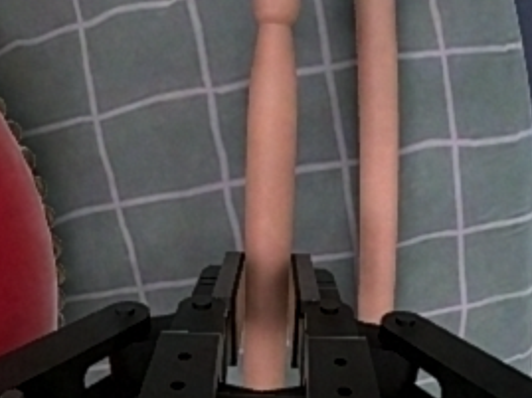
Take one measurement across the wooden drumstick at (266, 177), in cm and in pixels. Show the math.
True size ≈ 1.5 cm
Opposite edges: (245, 177), (294, 179)
Apparent size = sqrt((294 - 245)^2 + (179 - 177)^2) = 49 px
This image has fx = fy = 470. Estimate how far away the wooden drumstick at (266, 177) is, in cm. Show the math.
Depth = focal length * true size / apparent size = 470 * 1.5 / 49 = 14.4 cm
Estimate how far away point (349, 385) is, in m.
0.075
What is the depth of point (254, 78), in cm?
13.2
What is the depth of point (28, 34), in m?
0.170
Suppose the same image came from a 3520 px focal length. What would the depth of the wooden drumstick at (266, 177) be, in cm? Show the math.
Depth = focal length * true size / apparent size = 3520 * 1.5 / 49 = 107.8 cm
